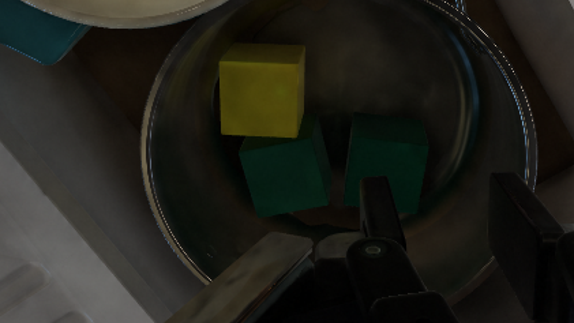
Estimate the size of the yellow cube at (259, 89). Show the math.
True size ≈ 3.3 cm
Opposite edges: (219, 89), (303, 91)
Size in the image = √((303 - 219)² + (91 - 89)²) = 84 px
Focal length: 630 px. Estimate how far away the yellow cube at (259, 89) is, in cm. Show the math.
Depth = focal length × true size / size in the image = 630 × 3.3 / 84 = 24.8 cm
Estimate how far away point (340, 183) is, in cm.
27.6
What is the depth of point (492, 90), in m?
0.242
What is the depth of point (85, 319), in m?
0.179
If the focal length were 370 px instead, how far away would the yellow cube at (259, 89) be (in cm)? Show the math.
Depth = focal length × true size / size in the image = 370 × 3.3 / 84 = 14.5 cm
